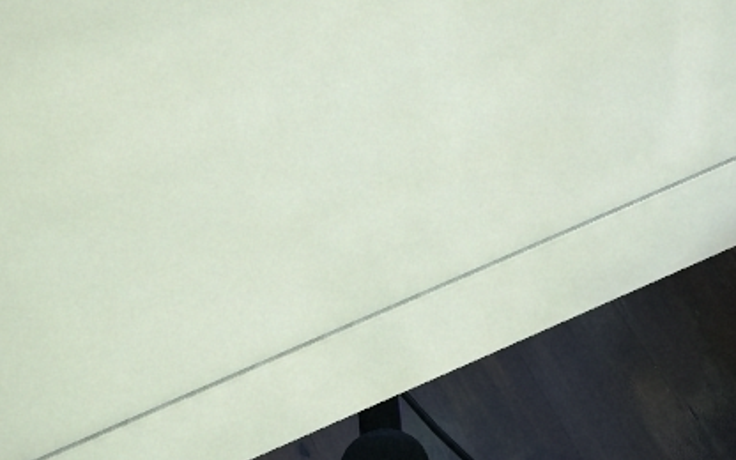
Prompt: Is the separation between the spot at pixel <232, 62> and the camera under 300 mm?
Options: No | Yes
Response: No

Prompt: How much larger is the depth of the spot at pixel <89, 375> than that of the spot at pixel <43, 50>?
Options: 64 mm | 127 mm
Response: 127 mm

Prompt: How far is the spot at pixel <636, 444> from me, looking through this camera?
Options: 895 mm | 2038 mm | 1350 mm
Response: 2038 mm

Prompt: How far back from the lens is the spot at pixel <227, 370>?
Options: 520 mm | 248 mm
Response: 520 mm

Prompt: Find the real distance, not the image one, between the spot at pixel <89, 375> and the spot at pixel <232, 62>.
Options: 570 mm | 1147 mm | 141 mm | 283 mm
Response: 141 mm

Prompt: Give me the range from the camera to the spot at pixel <163, 379>.
Options: 1121 mm | 507 mm | 341 mm | 754 mm
Response: 507 mm

Prompt: Tell me the distance from the viewpoint to the spot at pixel <540, 211>.
Options: 521 mm | 257 mm
Response: 521 mm

